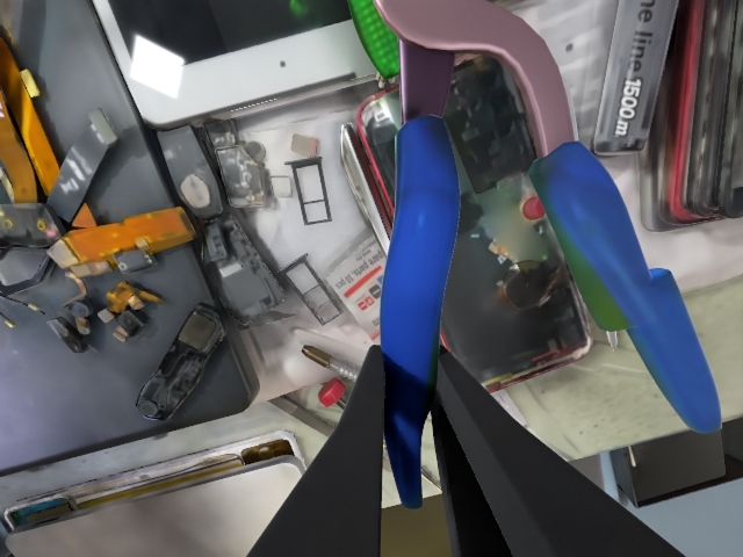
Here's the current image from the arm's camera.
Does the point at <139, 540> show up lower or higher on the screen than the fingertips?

Lower.

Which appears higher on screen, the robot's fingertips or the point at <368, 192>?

The point at <368, 192>.

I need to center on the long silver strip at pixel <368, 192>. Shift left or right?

Left.

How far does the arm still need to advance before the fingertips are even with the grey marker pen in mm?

Around 96 mm.

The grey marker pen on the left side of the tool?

No.

